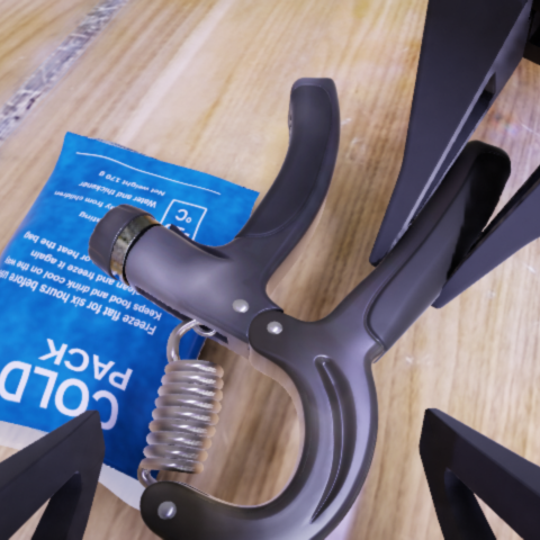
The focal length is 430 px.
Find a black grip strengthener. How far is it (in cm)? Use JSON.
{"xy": [348, 429], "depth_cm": 10.4}
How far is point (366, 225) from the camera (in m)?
0.25
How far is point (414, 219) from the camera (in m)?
0.13
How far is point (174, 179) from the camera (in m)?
0.25
